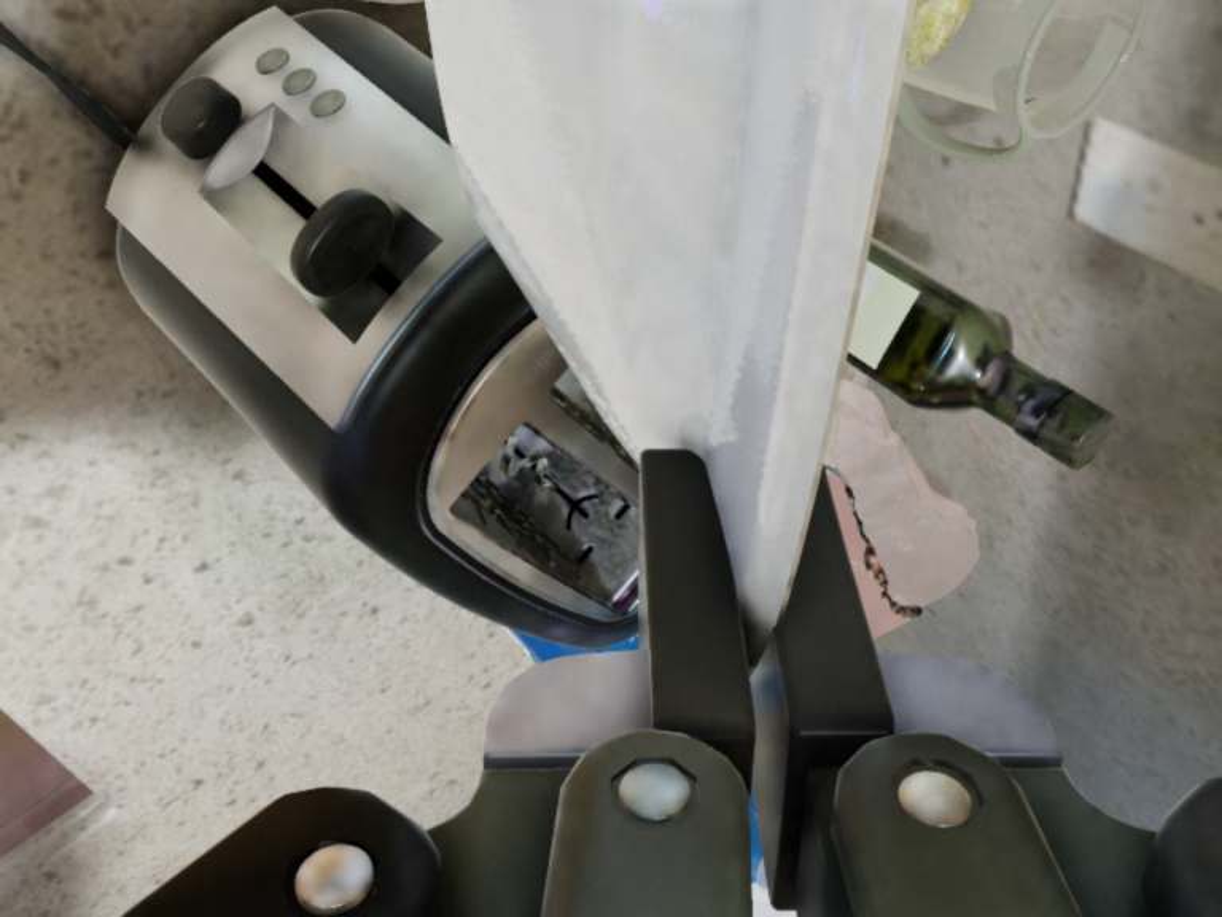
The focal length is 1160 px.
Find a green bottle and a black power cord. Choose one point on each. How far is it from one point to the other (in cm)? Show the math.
Green bottle: pixel (909, 331), depth ~ 54.3 cm
Black power cord: pixel (78, 97), depth ~ 42.0 cm
Offset in the image plane ~ 34.1 cm
Depth offset = 54.3 - 42.0 = 12.3 cm
Total distance = sqrt(offset in the image plane**2 + depth offset**2) = sqrt(34.1**2 + 12.3**2) = 36.3 cm
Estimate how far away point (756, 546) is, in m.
0.082
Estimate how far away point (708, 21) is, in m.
0.073
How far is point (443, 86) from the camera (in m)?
0.113
